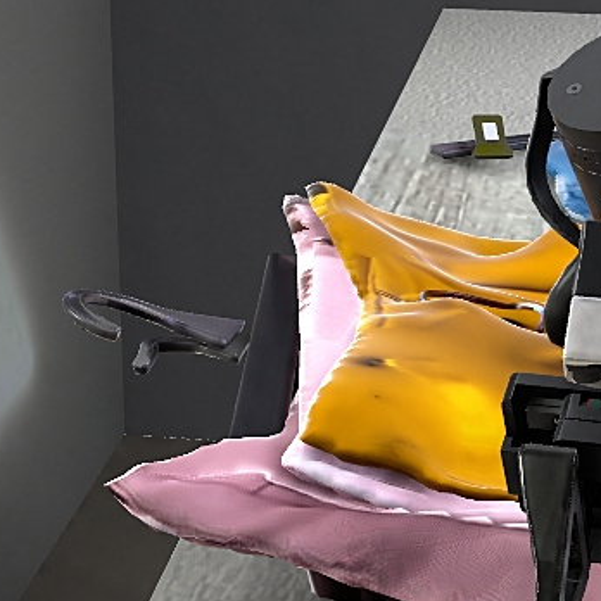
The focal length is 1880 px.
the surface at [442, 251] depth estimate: 1072 mm
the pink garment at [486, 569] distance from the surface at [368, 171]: 724 mm
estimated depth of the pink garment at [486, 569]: 715 mm
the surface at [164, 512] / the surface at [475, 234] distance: 563 mm
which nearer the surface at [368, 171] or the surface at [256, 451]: the surface at [256, 451]
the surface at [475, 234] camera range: 1266 mm
